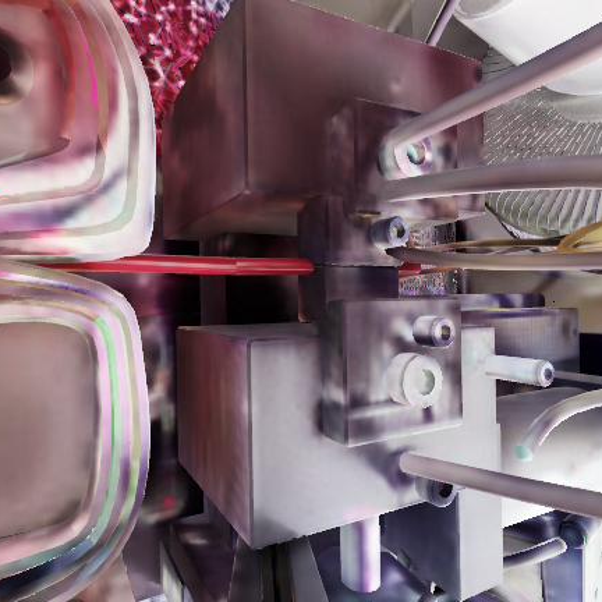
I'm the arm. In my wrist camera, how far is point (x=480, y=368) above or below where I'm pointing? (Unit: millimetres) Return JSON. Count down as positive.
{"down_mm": -43}
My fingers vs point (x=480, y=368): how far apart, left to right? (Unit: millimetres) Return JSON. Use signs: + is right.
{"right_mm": 54}
